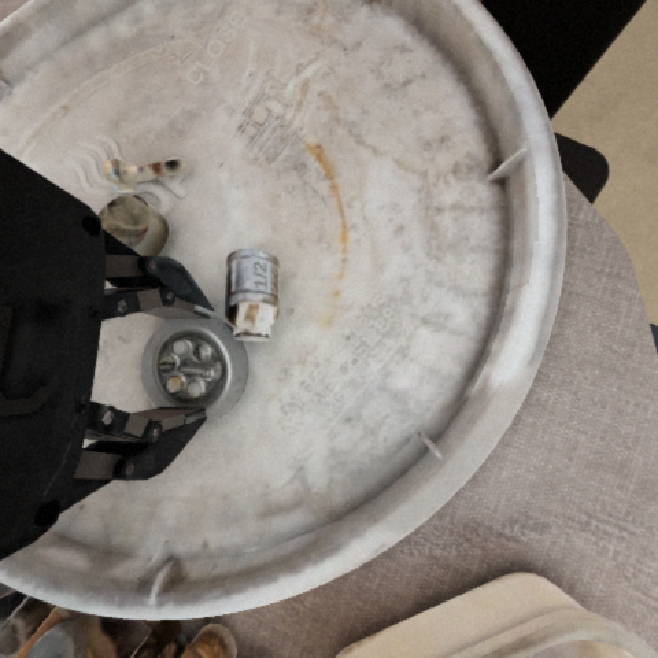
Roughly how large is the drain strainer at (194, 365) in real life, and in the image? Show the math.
True span ≈ 6.5 cm
Opposite edges: (144, 348), (246, 383)
Span in pixels = √((246 − 144)² + (383 − 348)²) = 108 px
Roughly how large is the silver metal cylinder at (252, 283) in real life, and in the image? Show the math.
True span ≈ 4.9 cm
Opposite edges: (252, 249), (252, 341)
Span in pixels = 341 − 249 = 92 px
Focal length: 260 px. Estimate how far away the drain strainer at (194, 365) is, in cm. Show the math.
Depth = focal length × true span / span in pixels = 260 × 6.5 / 108 = 15.6 cm
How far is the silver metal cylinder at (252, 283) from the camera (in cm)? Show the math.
Depth = focal length × true span / span in pixels = 260 × 4.9 / 92 = 13.8 cm
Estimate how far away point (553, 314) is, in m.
0.122
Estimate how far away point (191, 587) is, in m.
0.130
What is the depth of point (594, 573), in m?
0.131
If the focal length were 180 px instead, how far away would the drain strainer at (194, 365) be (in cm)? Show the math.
Depth = focal length × true span / span in pixels = 180 × 6.5 / 108 = 10.8 cm
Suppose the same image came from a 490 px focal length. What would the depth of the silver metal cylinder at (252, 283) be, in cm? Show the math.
Depth = focal length × true span / span in pixels = 490 × 4.9 / 92 = 26.1 cm
